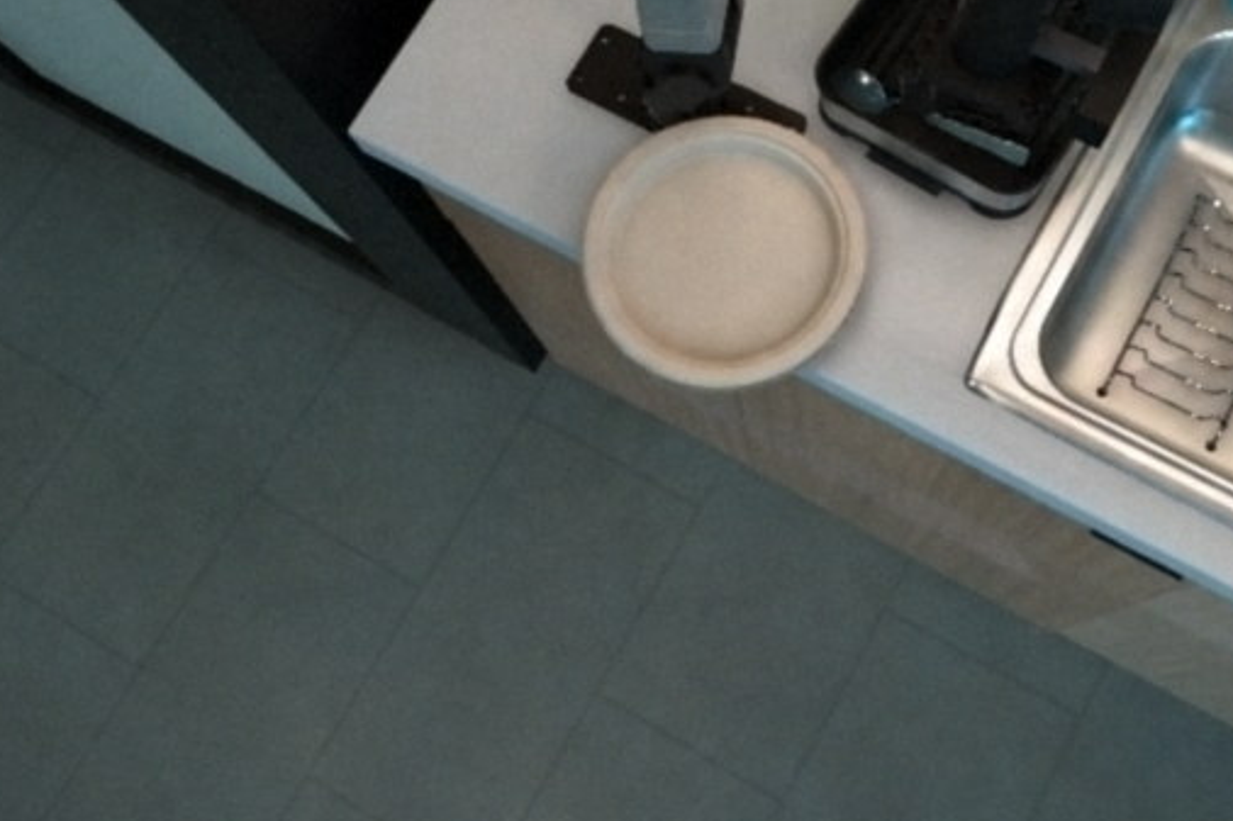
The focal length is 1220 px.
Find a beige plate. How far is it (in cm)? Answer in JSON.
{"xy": [756, 208], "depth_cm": 96.6}
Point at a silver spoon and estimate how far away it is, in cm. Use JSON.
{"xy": [858, 93], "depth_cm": 93.1}
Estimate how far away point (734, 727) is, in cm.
172.3
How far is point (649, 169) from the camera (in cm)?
97.1
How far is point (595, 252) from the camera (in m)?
0.951
